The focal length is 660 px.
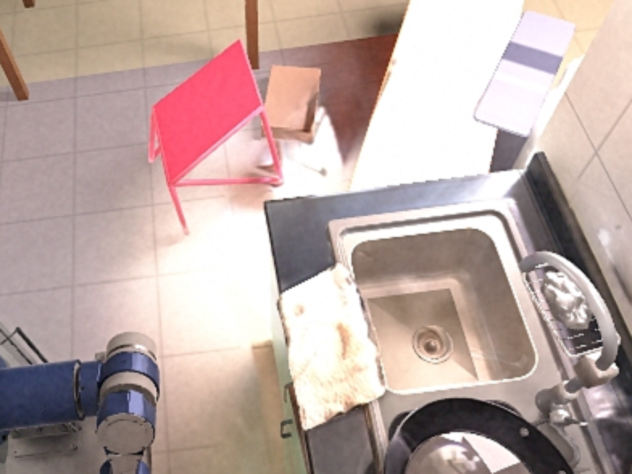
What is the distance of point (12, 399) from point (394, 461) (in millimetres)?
704

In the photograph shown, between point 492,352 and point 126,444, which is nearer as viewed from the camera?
point 126,444

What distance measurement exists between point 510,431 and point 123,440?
0.782 meters

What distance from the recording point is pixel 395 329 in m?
1.598

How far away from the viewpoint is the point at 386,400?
1.318 meters

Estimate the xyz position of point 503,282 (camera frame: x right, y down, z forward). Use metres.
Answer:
(0.388, 0.097, 1.487)

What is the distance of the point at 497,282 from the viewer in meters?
1.517

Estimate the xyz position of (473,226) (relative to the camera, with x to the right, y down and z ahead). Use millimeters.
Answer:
(337, -24, 1530)

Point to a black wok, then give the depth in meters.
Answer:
[411,434], 1.268 meters

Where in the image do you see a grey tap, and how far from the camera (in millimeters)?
[547,399], 1296 millimeters

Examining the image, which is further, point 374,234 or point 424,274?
point 424,274

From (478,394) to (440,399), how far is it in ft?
0.233

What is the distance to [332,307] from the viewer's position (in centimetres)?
140.1

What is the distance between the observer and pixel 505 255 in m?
1.497

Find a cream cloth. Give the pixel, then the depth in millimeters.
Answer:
[342, 360], 1344 millimeters

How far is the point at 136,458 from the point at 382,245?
847 millimetres

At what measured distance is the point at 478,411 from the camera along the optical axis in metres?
1.297

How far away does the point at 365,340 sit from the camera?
4.463ft

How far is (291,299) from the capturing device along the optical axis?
1.402 meters

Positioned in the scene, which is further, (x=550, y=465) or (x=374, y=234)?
(x=374, y=234)
